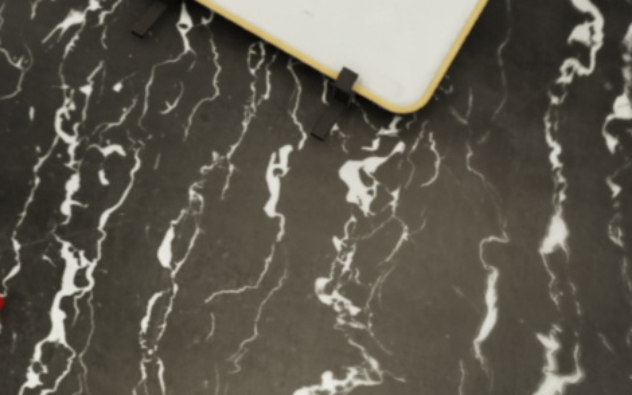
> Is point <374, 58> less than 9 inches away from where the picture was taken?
no
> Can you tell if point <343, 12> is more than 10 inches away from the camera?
yes
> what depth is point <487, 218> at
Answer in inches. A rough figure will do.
Roughly 23 inches from the viewpoint.
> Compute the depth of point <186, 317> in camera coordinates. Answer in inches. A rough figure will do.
Its depth is about 21 inches.
